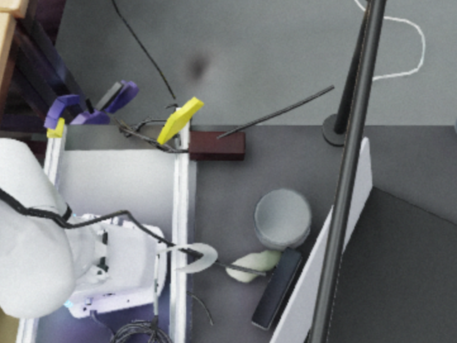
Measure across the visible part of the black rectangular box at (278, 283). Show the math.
Actual span ≈ 14.6 cm
Edge pixels: (258, 326), (295, 250)
Span in pixels = sqrt((295 - 258)^2 + (326 - 250)^2) = 85 px
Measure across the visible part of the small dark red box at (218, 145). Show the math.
Actual span ≈ 10.8 cm
Edge pixels: (188, 145), (245, 145)
Span in pixels = 245 - 188 = 57 px
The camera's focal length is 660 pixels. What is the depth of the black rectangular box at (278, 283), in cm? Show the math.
Depth = focal length * actual span / span in pixels = 660 * 14.6 / 85 = 113.4 cm
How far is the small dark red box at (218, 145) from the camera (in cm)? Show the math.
Depth = focal length * actual span / span in pixels = 660 * 10.8 / 57 = 125.1 cm
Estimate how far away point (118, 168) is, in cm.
130.4
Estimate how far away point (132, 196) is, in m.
1.284
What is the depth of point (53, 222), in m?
0.893
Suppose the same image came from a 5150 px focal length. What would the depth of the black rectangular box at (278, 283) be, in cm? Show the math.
Depth = focal length * actual span / span in pixels = 5150 * 14.6 / 85 = 884.6 cm
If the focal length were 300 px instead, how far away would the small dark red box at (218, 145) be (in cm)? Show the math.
Depth = focal length * actual span / span in pixels = 300 * 10.8 / 57 = 56.8 cm
